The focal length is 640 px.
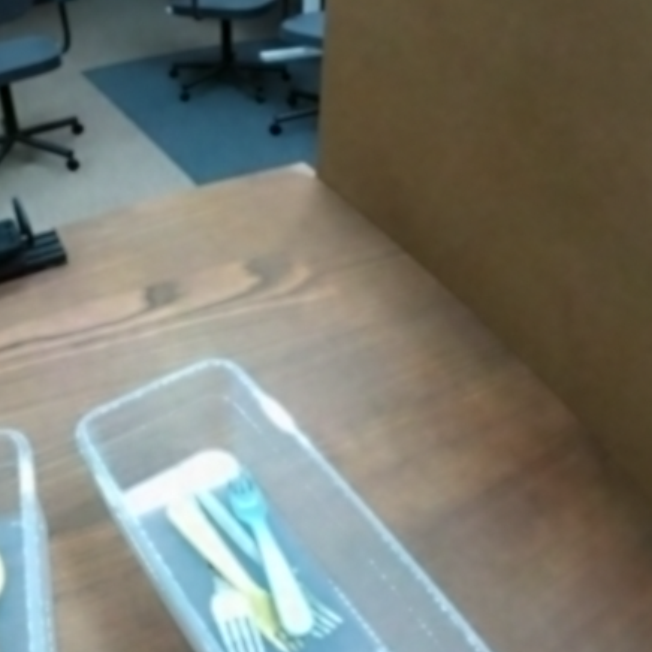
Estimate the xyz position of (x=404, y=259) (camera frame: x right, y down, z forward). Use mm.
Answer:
(96, -81, 776)

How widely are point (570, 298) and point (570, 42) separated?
0.231 meters

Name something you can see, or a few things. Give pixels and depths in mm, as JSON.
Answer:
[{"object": "light blue fork", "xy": [290, 618], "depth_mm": 402}, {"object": "yellow fork", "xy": [210, 540], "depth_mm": 451}]

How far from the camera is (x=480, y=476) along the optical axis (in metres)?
0.546

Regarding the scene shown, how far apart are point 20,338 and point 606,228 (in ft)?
1.889

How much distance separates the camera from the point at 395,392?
60.9 cm

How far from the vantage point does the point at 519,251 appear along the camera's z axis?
624 mm

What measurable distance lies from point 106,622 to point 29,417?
0.219m

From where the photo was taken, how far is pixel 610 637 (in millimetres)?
440

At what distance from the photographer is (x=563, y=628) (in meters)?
0.443

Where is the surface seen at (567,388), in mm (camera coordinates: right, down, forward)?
(245, 55, 615)

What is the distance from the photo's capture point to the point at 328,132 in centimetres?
84.3

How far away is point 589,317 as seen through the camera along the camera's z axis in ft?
1.863

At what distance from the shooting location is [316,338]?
0.652 metres

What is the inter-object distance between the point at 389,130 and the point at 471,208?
147mm
